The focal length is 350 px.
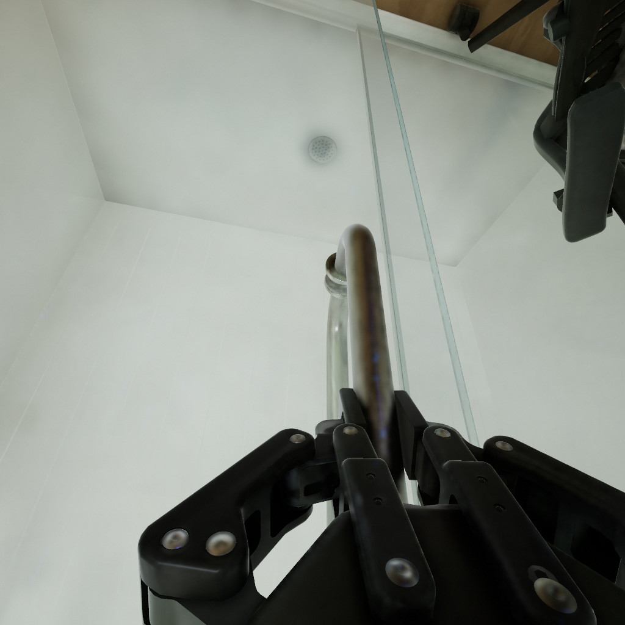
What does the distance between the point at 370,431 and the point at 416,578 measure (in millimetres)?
81

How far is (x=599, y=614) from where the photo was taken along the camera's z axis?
0.06 metres

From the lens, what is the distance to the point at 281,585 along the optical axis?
69 mm

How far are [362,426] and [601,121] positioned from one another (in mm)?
469

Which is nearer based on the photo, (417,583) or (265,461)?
(417,583)

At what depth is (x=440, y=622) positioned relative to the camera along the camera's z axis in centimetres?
6.2

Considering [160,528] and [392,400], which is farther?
[392,400]

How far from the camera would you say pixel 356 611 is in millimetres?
63

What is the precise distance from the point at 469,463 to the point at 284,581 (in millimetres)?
57

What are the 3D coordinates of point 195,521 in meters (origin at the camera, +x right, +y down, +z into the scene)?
(-0.026, 0.047, 0.078)

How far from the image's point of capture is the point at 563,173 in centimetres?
56.9

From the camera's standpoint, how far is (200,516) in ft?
0.26

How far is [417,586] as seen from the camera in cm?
6.1

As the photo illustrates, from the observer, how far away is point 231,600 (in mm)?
70

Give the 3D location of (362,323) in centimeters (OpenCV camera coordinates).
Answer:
(2.5, 0.5, 17.2)

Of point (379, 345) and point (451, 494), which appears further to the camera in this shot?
point (379, 345)

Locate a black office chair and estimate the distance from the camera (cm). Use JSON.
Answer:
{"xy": [591, 147], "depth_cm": 40.9}

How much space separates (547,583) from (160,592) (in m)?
0.07
